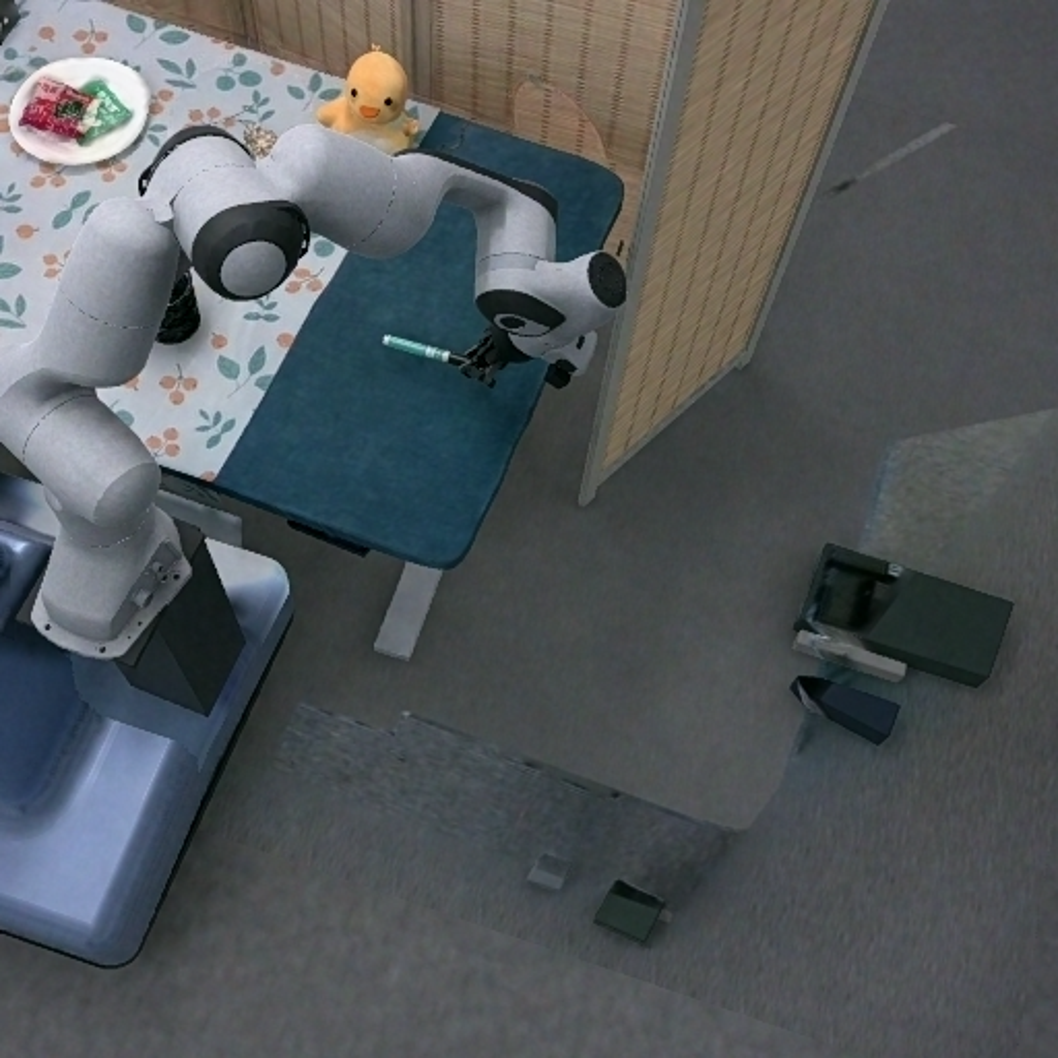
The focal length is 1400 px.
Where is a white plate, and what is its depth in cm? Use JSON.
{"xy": [112, 141], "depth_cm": 214.9}
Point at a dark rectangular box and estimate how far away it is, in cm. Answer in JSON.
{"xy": [908, 606], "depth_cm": 266.5}
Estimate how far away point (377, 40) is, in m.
2.569
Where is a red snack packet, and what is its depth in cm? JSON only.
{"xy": [54, 104], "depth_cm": 214.1}
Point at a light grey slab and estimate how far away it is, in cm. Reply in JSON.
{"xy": [846, 656], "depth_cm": 264.6}
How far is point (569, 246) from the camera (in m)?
2.116
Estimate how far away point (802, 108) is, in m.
2.098
